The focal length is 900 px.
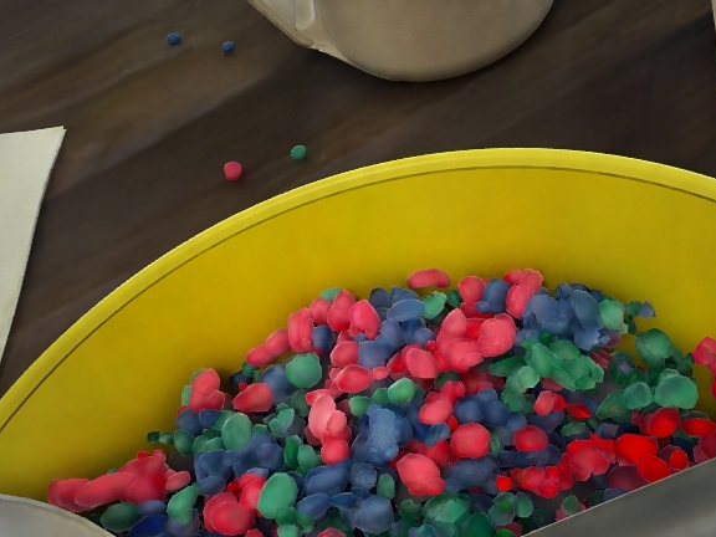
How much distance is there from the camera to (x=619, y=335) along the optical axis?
0.17 metres

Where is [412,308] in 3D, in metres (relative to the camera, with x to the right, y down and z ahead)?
(0.010, 0.008, 0.170)

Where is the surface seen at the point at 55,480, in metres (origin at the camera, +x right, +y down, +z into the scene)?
(-0.055, 0.039, 0.167)

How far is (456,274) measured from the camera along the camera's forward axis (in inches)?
7.02

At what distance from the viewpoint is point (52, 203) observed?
0.30 m

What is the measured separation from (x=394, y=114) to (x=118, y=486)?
0.503 feet

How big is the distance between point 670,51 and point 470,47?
5.9cm

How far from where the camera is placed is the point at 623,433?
165 mm

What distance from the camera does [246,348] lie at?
0.18 metres

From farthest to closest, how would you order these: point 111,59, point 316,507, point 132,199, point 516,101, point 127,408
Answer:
point 111,59 > point 132,199 > point 516,101 > point 127,408 > point 316,507

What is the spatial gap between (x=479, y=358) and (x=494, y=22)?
131 millimetres

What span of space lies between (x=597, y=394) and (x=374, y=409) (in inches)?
1.62

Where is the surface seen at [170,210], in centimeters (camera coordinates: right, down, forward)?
(-5.8, -1.8, 28.2)

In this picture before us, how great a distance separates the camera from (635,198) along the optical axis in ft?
0.51

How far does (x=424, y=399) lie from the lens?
0.17 meters

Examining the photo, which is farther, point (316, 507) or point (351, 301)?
point (351, 301)

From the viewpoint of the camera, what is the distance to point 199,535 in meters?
0.16

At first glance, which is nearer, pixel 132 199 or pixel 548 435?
pixel 548 435

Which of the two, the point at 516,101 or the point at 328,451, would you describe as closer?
the point at 328,451

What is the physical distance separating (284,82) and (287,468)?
0.557 feet

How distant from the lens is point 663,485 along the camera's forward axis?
12.4 cm

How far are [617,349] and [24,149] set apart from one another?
0.23 meters

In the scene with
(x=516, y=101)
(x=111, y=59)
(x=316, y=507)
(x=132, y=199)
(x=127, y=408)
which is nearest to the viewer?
(x=316, y=507)
